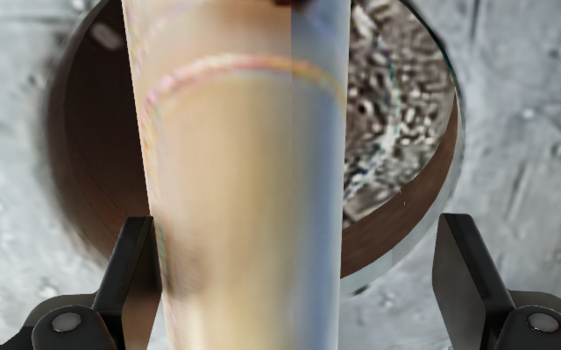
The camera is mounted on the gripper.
Please determine how far apart the surface at (489,241) and the surface at (138,24) are. [m]
around 0.125 m
Distance of the surface at (387,309) from the lens (m)?
around 0.204 m
Camera-to-surface at (493,321) range (m)?
around 0.118 m
What distance is the surface at (318,340) from the camera at (m)?
around 0.159 m
how far away is the surface at (54,42) from the camera in this shot
[m]
around 0.162 m
Of the two, the surface at (489,241) and the surface at (188,20), which one is farther back?
the surface at (489,241)
